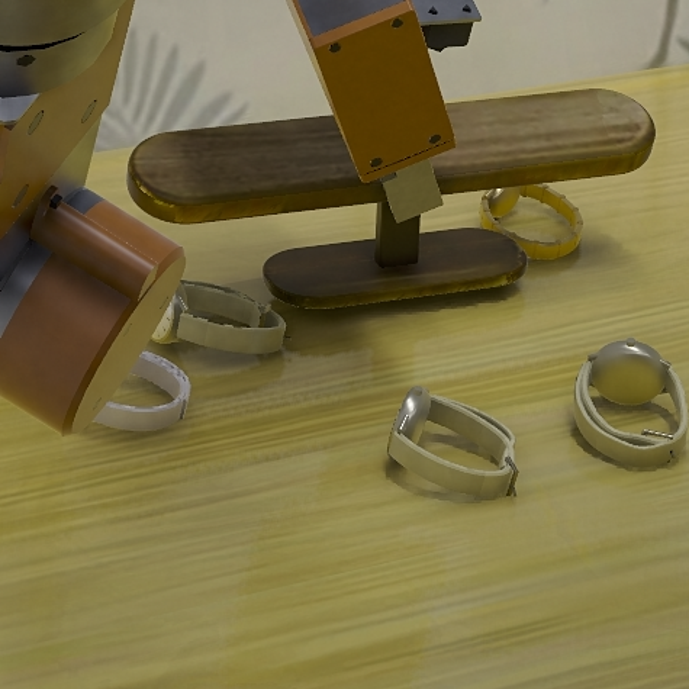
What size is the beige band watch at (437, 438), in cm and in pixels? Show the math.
Actual size ≈ 5.6 cm
Edge pixels: (394, 420), (518, 472)
Apparent size = √((518 - 394)² + (472 - 420)²) = 134 px
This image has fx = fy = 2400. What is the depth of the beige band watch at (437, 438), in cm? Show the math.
Depth = focal length × actual size / apparent size = 2400 × 5.6 / 134 = 100.3 cm
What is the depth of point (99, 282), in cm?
64.6
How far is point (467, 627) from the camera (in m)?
0.92
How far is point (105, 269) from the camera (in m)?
0.64
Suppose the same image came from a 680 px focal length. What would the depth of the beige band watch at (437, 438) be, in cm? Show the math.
Depth = focal length × actual size / apparent size = 680 × 5.6 / 134 = 28.4 cm
